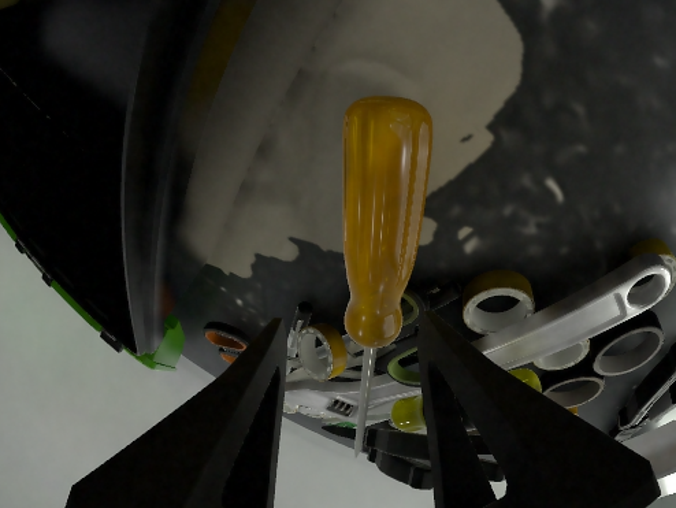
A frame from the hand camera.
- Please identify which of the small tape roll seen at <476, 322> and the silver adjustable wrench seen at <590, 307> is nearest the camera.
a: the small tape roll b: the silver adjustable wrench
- b: the silver adjustable wrench
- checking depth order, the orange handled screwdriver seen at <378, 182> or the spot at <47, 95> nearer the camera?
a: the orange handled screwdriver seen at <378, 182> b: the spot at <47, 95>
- a: the orange handled screwdriver seen at <378, 182>
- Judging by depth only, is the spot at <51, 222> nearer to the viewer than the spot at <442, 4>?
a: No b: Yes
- a: No
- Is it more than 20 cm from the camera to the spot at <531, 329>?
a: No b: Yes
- a: No
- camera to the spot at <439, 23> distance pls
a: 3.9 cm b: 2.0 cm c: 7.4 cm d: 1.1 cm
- c: 7.4 cm
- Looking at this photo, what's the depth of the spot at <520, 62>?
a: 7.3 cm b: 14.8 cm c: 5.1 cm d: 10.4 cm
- a: 7.3 cm
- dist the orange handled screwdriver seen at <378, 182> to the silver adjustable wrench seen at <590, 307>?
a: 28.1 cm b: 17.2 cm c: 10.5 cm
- c: 10.5 cm
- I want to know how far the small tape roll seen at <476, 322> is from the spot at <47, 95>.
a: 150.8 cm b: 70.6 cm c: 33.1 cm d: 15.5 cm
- c: 33.1 cm
